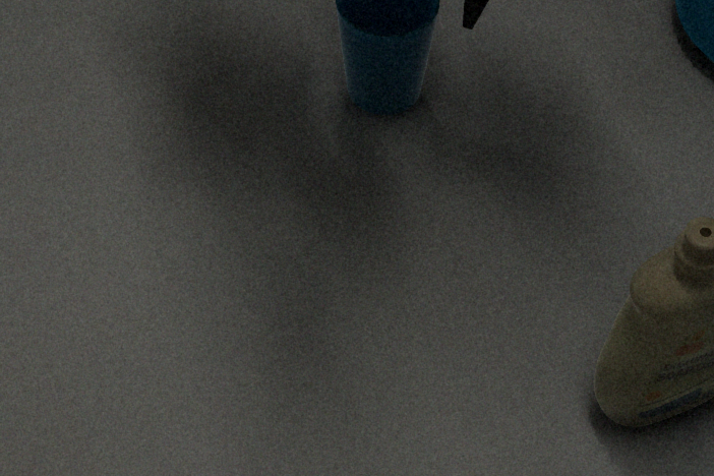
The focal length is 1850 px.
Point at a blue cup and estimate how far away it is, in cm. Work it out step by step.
Pixel: (391, 83)
Edges: (340, 39), (432, 39)
Span in the image = 432 - 340 = 92 px
True span ≈ 3.6 cm
Depth = focal length × true span / span in the image = 1850 × 3.6 / 92 = 72.4 cm
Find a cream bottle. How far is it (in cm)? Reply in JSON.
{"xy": [645, 373], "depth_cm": 64.3}
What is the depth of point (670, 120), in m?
0.772
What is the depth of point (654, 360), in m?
0.638
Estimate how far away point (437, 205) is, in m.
0.732
